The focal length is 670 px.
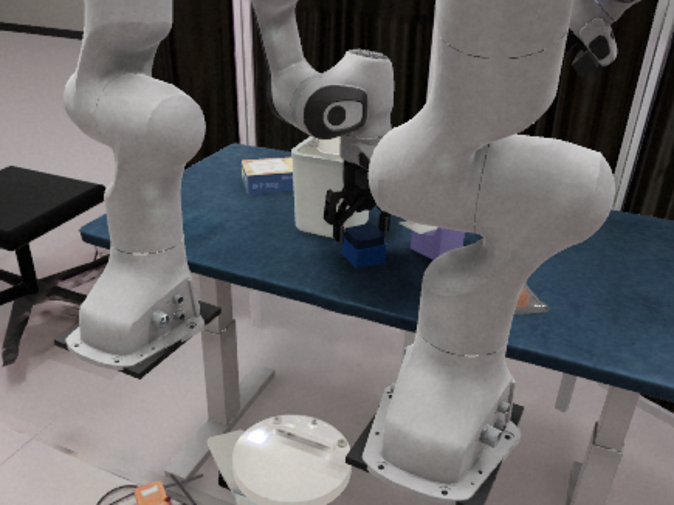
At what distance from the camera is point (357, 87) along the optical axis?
108.8 centimetres

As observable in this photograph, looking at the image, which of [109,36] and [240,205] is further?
[240,205]

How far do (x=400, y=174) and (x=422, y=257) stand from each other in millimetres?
602

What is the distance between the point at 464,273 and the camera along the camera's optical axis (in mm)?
755

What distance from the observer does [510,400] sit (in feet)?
2.800

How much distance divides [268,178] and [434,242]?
456 millimetres

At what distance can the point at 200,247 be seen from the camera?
1.311 metres

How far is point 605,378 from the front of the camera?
1.020m

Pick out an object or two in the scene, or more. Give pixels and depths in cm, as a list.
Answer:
- office chair (5, 205): 204.8 cm
- blue block (369, 242): 124.1 cm

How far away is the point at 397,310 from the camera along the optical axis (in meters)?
1.132

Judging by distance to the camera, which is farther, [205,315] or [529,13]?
[205,315]

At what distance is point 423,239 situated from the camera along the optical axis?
1.296 metres

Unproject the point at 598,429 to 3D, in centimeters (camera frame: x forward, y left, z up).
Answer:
(140.0, -54.1, -36.7)

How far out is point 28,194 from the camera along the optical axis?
2.126 metres

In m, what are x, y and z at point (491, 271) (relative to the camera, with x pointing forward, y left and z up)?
(0.727, -0.165, -0.021)

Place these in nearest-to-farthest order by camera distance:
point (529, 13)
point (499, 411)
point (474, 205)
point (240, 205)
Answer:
point (529, 13) < point (474, 205) < point (499, 411) < point (240, 205)

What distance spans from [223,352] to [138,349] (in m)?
0.763

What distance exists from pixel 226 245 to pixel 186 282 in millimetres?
297
